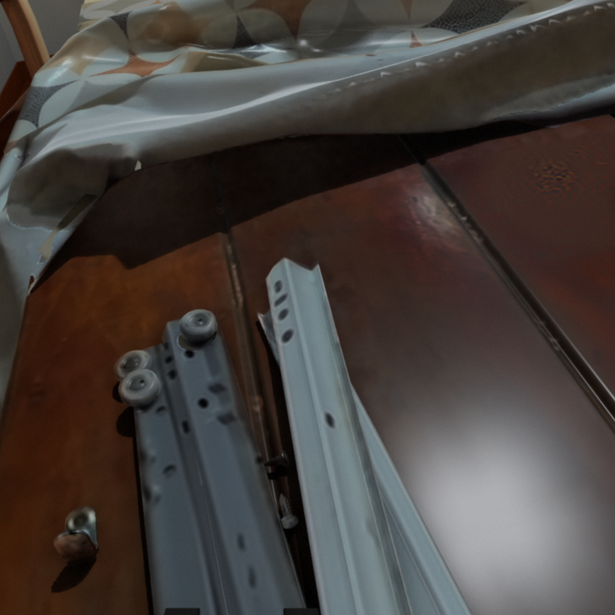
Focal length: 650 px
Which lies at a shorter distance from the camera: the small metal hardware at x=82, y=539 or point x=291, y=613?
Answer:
Point x=291, y=613.
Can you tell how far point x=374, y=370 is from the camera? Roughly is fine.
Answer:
29 centimetres.
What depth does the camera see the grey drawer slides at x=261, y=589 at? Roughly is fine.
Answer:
21 centimetres.
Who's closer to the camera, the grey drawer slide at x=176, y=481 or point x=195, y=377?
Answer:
The grey drawer slide at x=176, y=481.
